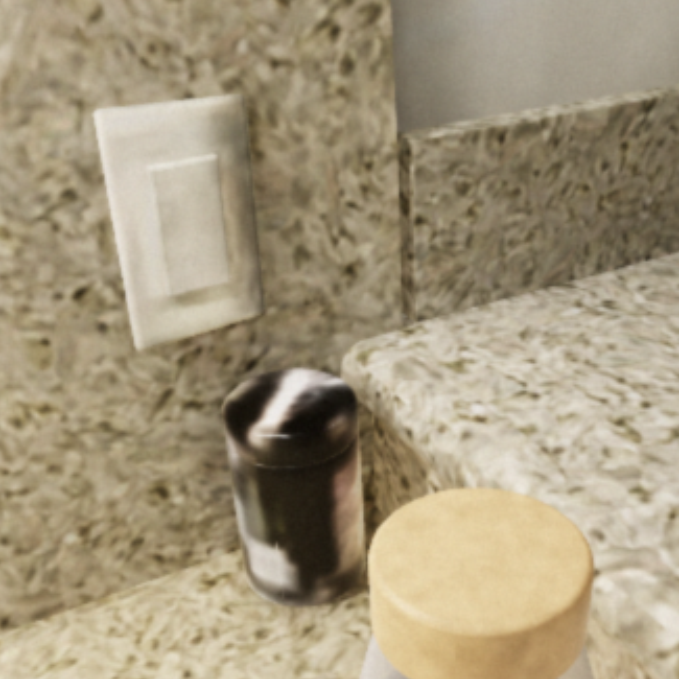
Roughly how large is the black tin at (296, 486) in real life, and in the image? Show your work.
Real size ≈ 13.1 cm
Edges: (286, 369), (307, 607)
Size in pixels = √((307 - 286)² + (607 - 369)²) = 239 px
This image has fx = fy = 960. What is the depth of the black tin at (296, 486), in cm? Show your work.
Depth = focal length × real size / size in pixels = 960 × 13.1 / 239 = 52.6 cm
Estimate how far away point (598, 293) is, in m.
0.596
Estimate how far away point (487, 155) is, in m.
0.536
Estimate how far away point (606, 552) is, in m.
0.388
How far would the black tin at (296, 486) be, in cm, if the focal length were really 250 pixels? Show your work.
Depth = focal length × real size / size in pixels = 250 × 13.1 / 239 = 13.7 cm
